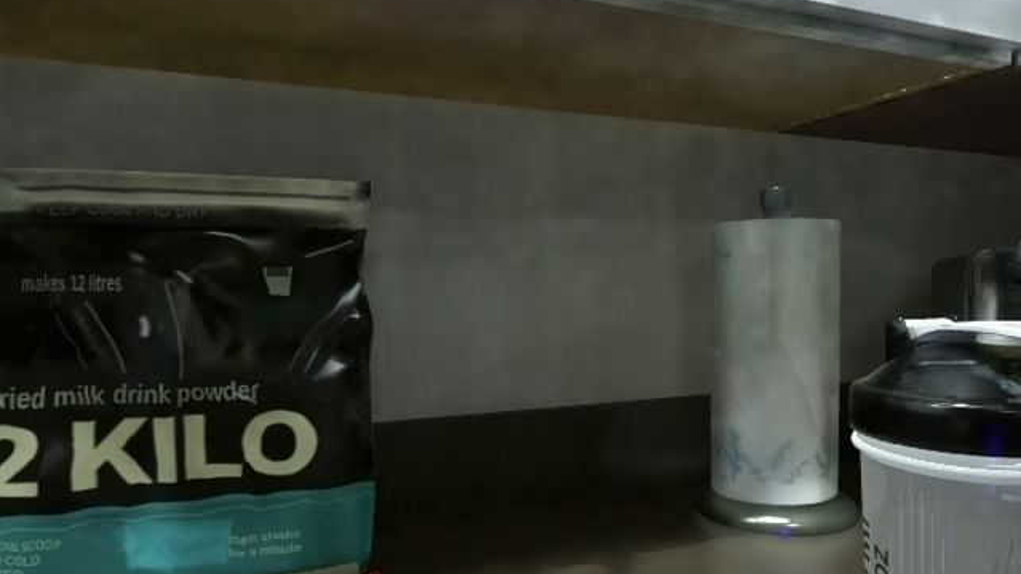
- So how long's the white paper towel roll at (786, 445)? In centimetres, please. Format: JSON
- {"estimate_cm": 27.9}
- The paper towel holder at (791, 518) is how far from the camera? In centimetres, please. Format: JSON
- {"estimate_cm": 67.6}
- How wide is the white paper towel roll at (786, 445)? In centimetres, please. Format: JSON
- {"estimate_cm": 12.7}
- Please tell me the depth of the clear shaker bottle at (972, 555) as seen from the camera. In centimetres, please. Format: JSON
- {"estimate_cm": 28.0}
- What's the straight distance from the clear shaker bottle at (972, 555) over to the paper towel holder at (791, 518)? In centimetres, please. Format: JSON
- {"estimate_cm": 41.1}
